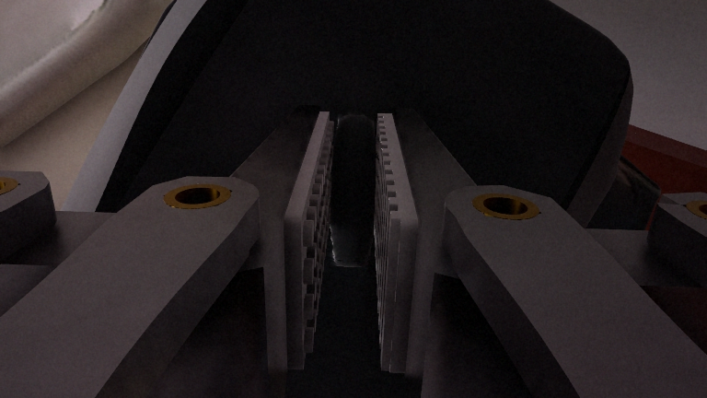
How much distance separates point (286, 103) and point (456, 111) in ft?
0.146

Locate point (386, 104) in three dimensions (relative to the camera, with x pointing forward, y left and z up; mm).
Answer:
(118, -8, 22)

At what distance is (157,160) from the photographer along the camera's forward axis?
0.379 ft

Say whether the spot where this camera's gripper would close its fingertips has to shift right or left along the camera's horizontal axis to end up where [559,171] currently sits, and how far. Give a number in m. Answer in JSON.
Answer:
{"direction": "right", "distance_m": 0.057}

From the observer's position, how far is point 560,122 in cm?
13.9

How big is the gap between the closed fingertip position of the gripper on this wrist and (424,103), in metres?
0.031

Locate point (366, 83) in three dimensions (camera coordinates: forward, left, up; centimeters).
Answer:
(11.8, -0.3, 2.7)

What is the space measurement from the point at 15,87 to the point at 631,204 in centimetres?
31.7

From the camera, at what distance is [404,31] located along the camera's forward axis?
0.415ft

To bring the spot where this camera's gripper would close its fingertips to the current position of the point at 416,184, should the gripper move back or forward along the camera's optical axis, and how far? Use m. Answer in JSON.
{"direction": "back", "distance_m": 0.043}

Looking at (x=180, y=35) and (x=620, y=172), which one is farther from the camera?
(x=620, y=172)

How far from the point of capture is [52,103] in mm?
281

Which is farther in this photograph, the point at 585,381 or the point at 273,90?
the point at 273,90

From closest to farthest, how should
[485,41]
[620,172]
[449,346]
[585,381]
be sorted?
[585,381] → [449,346] → [485,41] → [620,172]

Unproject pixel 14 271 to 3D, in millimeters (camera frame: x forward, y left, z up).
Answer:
(43, 29, -6)

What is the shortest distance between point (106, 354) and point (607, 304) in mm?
30

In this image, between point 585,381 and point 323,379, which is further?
point 323,379

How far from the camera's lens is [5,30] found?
25.6cm

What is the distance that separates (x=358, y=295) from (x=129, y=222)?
8.7 centimetres

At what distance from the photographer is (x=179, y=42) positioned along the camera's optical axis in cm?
12.0

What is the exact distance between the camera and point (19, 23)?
0.839 ft

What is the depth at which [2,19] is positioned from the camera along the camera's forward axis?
25.6cm

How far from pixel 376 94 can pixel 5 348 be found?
0.327 feet

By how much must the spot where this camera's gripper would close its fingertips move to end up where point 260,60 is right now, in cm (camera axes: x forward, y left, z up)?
(0.8, 2.2, 2.5)

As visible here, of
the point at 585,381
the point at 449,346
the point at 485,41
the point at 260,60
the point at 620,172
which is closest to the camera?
the point at 585,381

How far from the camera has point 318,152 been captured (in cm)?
7.8
